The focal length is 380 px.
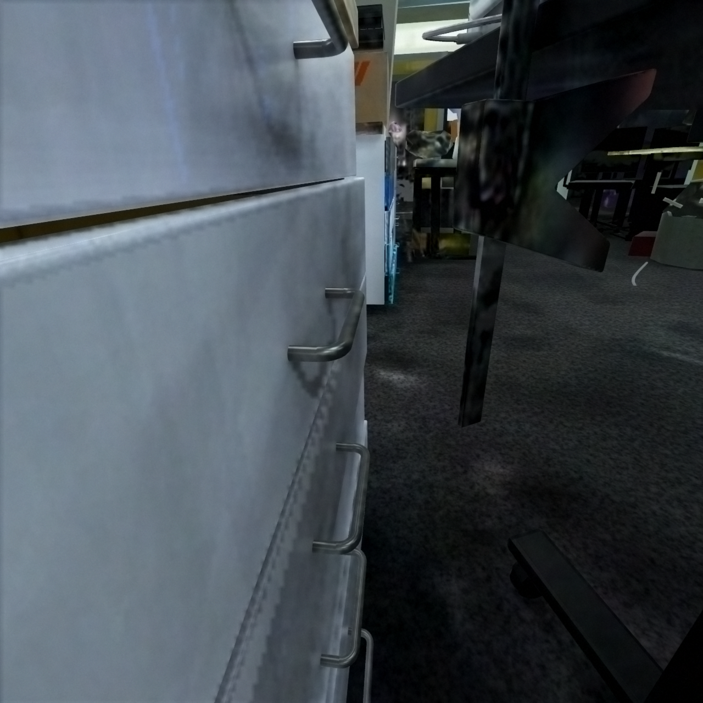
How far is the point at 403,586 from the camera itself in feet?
2.24

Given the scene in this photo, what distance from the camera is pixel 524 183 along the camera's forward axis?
7.97 inches

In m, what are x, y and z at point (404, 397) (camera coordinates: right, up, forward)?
(0.172, -0.149, 1.230)

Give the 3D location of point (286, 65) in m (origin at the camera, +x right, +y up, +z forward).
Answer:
(-0.035, 0.154, 0.204)

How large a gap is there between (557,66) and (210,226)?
226 millimetres

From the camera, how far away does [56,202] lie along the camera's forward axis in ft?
0.23

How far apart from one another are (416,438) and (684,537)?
1.889 feet

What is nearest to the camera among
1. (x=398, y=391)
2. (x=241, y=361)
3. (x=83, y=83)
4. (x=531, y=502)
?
(x=83, y=83)

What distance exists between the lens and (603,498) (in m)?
0.84

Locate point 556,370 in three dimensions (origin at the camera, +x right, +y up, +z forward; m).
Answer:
(0.730, -0.067, 1.351)

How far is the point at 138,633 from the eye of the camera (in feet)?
0.26

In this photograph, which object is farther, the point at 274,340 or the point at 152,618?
the point at 274,340

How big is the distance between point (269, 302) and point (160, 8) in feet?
0.30

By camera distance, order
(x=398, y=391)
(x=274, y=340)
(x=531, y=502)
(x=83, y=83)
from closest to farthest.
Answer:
(x=83, y=83), (x=274, y=340), (x=531, y=502), (x=398, y=391)

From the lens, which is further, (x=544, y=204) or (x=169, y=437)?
(x=544, y=204)

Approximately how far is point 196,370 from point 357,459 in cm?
52.9

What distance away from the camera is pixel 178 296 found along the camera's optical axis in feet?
0.30

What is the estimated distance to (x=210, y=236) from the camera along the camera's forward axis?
107mm

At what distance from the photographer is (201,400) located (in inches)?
4.11

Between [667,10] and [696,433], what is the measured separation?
1254mm

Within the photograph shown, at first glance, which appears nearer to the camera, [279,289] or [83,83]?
[83,83]

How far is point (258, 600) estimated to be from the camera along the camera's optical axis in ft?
0.49

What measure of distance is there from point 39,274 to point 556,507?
97.7cm
